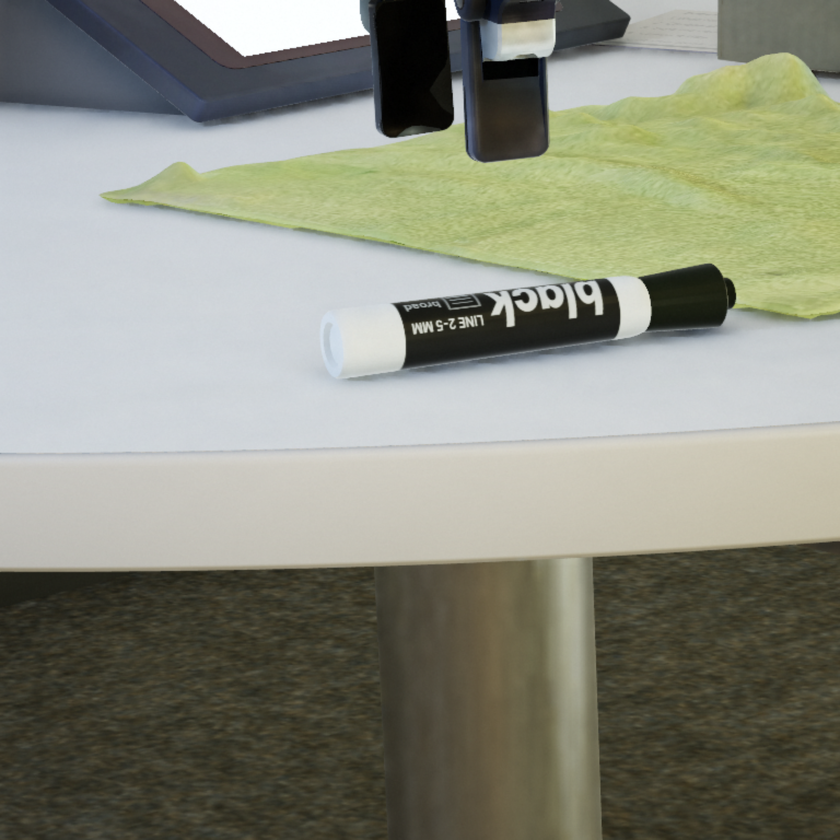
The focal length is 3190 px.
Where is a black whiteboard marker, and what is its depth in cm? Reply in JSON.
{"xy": [373, 349], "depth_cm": 84.5}
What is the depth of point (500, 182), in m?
1.135
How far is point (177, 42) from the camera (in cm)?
137.2
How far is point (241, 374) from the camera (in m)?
0.862
